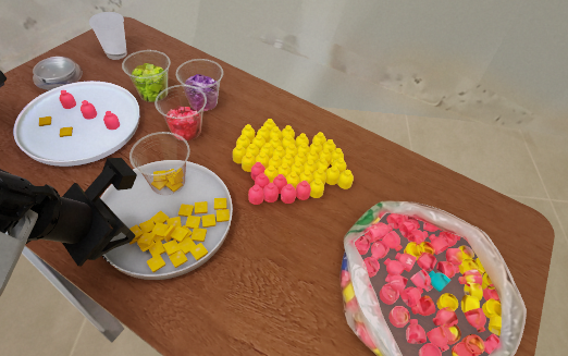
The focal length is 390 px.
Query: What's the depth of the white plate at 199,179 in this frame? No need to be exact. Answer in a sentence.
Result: The camera is 29 inches from the white plate at 199,179.
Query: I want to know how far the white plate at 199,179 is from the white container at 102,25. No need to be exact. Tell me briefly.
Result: Straight line: 20 inches.
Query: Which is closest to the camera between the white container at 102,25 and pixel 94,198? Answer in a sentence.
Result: Pixel 94,198 is in front.
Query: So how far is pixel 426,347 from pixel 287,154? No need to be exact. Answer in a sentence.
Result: They're about 16 inches apart.
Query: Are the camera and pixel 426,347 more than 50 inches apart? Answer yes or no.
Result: No
